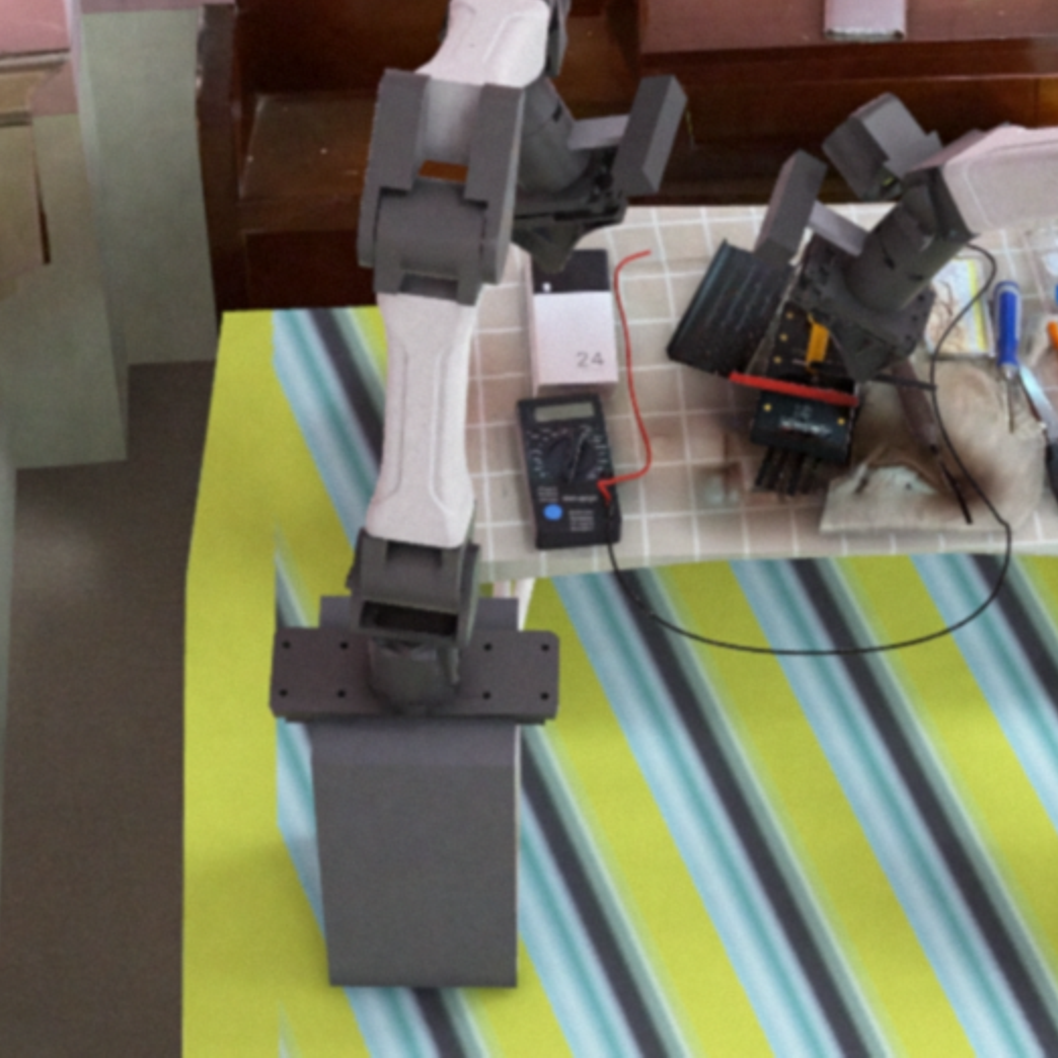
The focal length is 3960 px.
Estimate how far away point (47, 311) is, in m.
3.677
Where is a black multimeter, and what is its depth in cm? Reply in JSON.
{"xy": [562, 479], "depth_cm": 294.3}
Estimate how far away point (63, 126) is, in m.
3.478
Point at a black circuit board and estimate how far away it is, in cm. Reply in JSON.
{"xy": [787, 416], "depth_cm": 299.4}
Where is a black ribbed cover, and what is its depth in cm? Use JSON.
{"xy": [720, 309], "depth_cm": 307.7}
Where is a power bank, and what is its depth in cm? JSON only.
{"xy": [858, 11], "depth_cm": 323.8}
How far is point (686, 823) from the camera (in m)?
3.047
